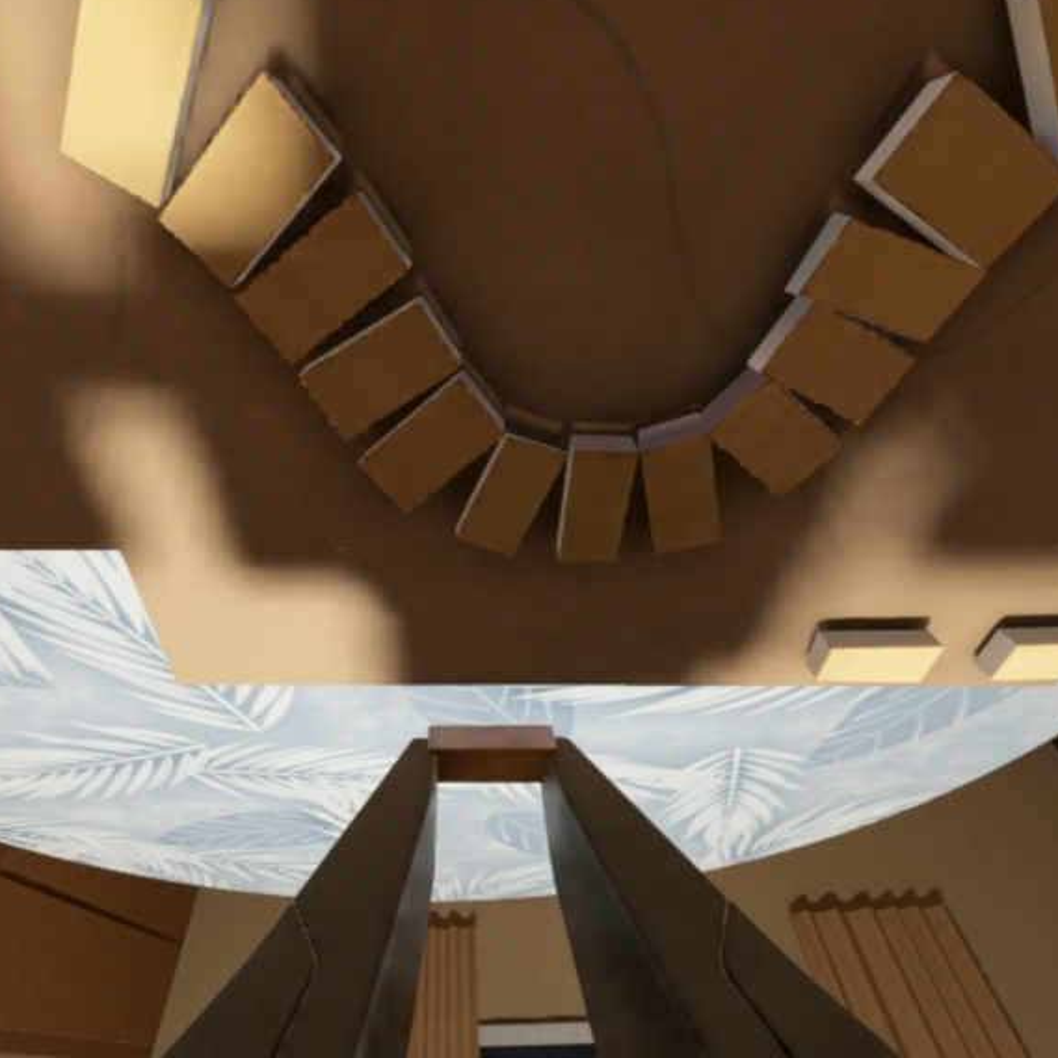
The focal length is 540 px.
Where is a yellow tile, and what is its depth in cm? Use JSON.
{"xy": [216, 209], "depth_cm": 5.7}
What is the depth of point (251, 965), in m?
0.05
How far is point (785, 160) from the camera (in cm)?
6.0
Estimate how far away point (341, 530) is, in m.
0.09
